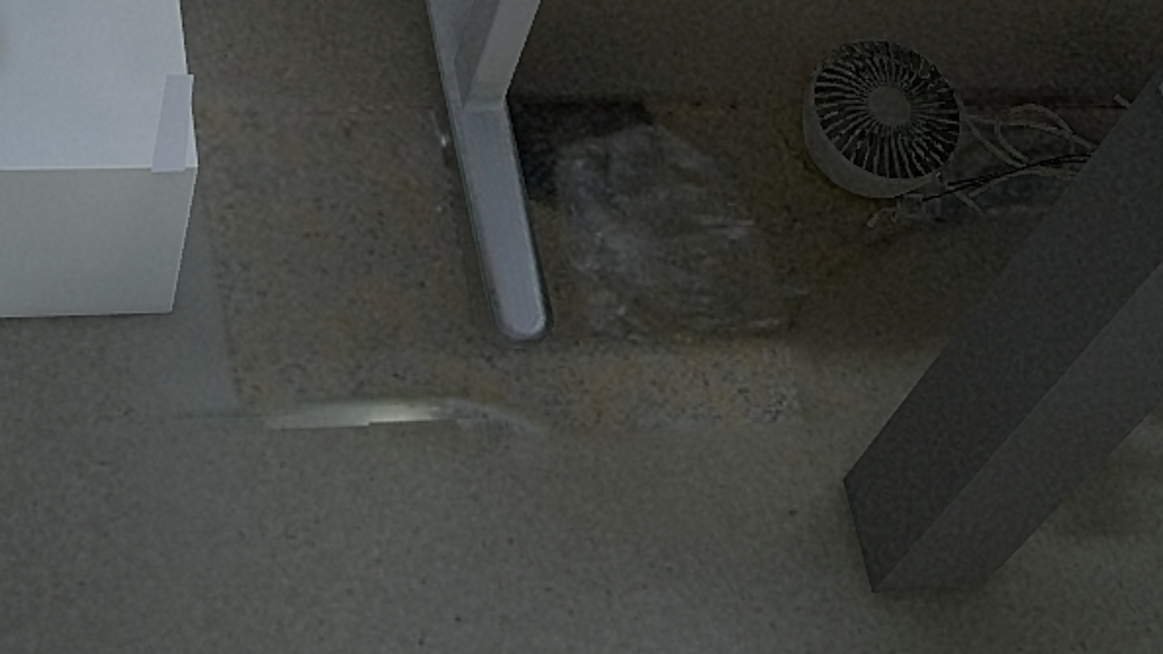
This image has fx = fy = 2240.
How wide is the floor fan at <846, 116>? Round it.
0.2 m.
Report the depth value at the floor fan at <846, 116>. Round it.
2.8 m.
